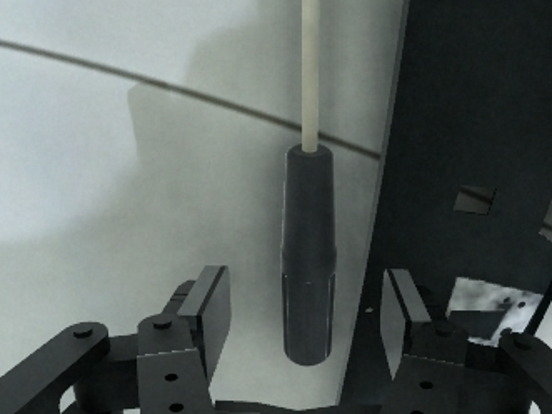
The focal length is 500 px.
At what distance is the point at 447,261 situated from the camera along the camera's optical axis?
0.167 m

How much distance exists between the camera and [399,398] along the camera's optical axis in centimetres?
7.6

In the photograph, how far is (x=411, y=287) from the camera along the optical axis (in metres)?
0.134

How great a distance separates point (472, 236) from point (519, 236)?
18 mm

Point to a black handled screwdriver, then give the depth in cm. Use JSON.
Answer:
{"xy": [301, 339], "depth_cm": 16.5}

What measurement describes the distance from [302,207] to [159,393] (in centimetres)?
7.4

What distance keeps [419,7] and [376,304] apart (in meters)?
0.105

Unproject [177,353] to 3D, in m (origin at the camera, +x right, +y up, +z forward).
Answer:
(-0.019, -0.028, 0.091)

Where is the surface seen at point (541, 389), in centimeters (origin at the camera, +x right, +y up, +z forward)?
(5.2, -3.5, 8.4)

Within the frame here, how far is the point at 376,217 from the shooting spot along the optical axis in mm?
158

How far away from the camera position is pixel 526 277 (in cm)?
17.1

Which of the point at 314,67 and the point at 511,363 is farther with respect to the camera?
the point at 314,67

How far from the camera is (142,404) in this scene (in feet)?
0.246

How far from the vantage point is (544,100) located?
0.136 m

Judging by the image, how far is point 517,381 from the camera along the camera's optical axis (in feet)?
0.302

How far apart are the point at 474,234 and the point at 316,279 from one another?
2.29 inches

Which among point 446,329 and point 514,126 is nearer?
point 446,329

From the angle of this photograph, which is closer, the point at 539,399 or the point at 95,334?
the point at 539,399
